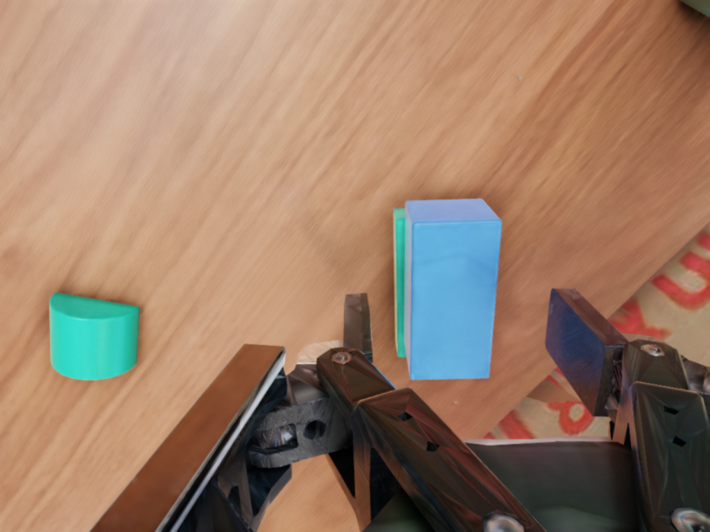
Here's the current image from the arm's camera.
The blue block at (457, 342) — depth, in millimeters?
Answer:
183
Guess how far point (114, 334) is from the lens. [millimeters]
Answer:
216
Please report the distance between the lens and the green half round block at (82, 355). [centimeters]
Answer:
21.4
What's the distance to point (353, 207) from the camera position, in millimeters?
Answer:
211
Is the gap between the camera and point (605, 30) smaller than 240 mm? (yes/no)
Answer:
yes
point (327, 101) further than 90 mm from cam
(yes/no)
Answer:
yes
